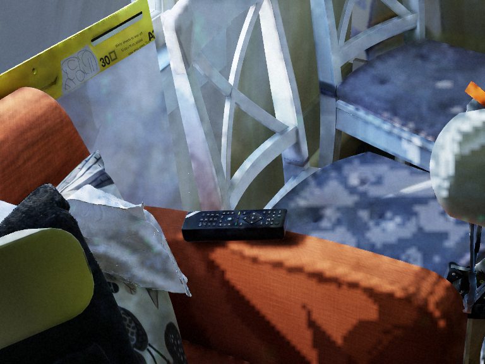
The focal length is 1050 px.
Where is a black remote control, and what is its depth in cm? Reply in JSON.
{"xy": [196, 221], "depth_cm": 163.7}
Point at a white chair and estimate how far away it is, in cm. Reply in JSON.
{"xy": [413, 19], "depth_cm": 261.8}
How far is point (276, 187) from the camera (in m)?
2.901
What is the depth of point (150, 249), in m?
1.442
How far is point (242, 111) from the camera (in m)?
2.608
